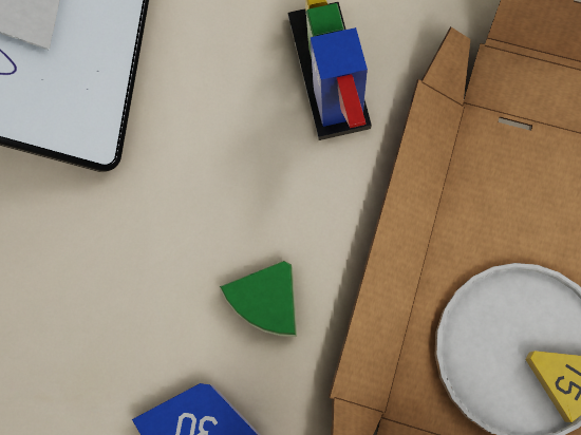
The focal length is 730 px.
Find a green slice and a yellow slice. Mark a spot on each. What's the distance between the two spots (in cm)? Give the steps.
Green slice: pixel (249, 295), depth ≈ 49.6 cm
Yellow slice: pixel (574, 375), depth ≈ 47.3 cm
Difference in the image plane ≈ 21.7 cm
Depth difference = 49.6 - 47.3 = 2.3 cm
Straight-line distance = √(difference in the image plane² + depth difference²) = √(21.7² + 2.3²) = 21.8 cm
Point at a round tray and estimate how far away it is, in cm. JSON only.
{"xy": [536, 299], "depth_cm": 50.3}
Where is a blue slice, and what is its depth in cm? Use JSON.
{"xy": [187, 424], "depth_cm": 47.5}
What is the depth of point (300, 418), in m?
0.491
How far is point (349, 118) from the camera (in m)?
0.447
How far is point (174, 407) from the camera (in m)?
0.478
